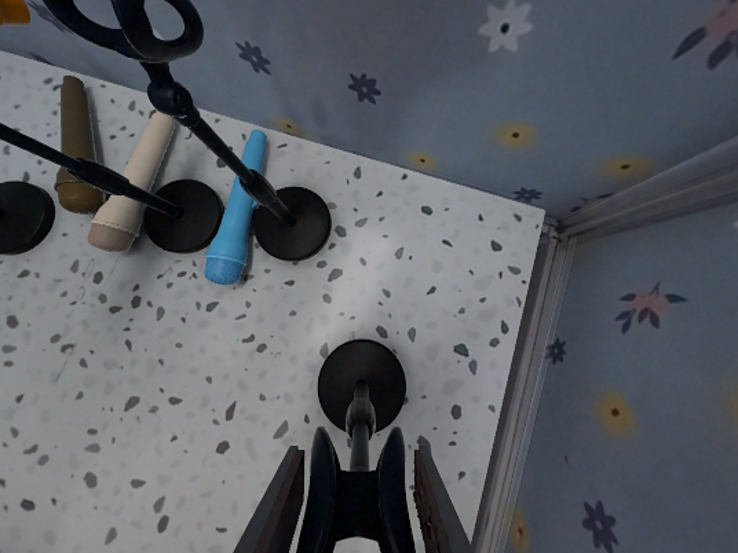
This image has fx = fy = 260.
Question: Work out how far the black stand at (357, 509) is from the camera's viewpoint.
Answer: 4.2 inches.

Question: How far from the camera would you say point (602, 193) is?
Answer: 12.6 inches.

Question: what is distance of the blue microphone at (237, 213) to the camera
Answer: 13.5 inches.

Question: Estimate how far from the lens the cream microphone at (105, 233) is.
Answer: 13.1 inches.

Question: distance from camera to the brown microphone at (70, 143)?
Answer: 13.8 inches.

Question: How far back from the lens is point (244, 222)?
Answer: 13.8 inches.

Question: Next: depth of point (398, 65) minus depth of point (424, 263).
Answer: -5.8 inches.

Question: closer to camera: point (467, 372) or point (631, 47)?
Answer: Point (631, 47).

